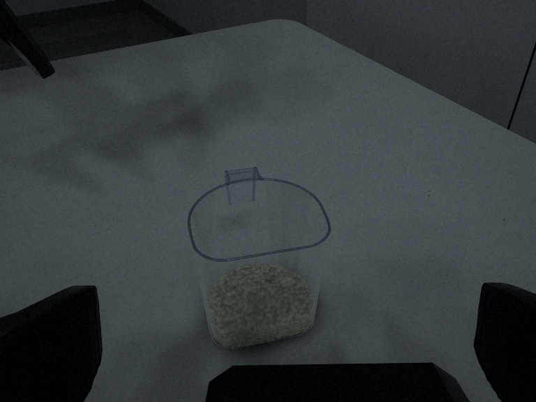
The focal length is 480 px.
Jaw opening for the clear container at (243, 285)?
0.064m
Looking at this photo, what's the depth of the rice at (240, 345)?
Maybe 0.270m.
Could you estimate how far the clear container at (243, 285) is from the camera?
Depth: 0.236m.
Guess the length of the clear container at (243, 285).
Estimated 0.099m.
